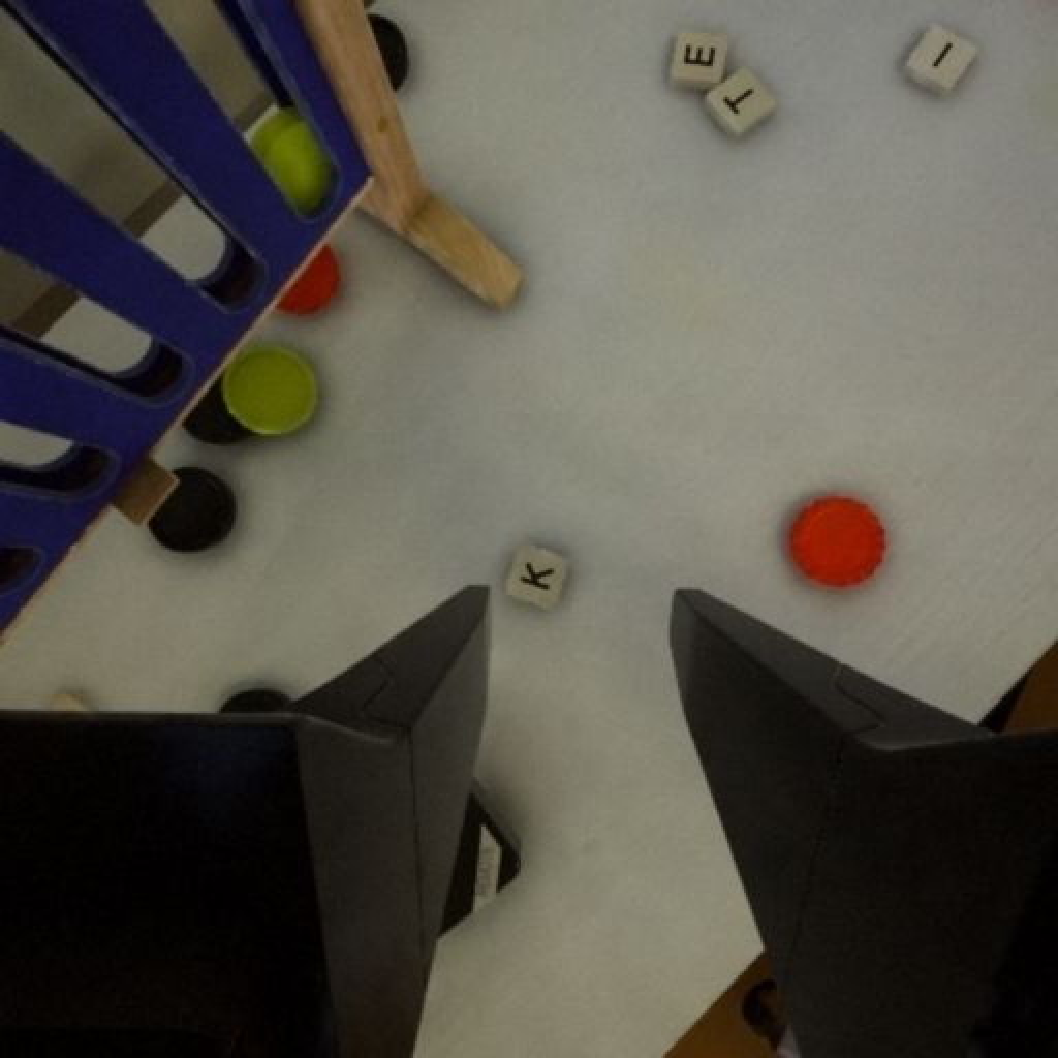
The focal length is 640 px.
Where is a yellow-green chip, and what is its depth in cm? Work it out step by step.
Position in the image: (284, 397)
Opposite edges: (269, 345), (269, 433)
Size in pixels = 433 − 345 = 88 px
True size ≈ 3.3 cm
Depth = focal length × true size / size in pixels = 640 × 3.3 / 88 = 24.0 cm
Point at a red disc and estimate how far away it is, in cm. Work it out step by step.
Position in the image: (844, 527)
Opposite edges: (789, 541), (883, 541)
Size in pixels = 883 − 789 = 94 px
True size ≈ 3.2 cm
Depth = focal length × true size / size in pixels = 640 × 3.2 / 94 = 21.8 cm
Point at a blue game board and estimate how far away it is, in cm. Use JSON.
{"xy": [104, 259], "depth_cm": 14.2}
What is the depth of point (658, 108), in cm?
24.9
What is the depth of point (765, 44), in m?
0.248
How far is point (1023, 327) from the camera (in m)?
0.234
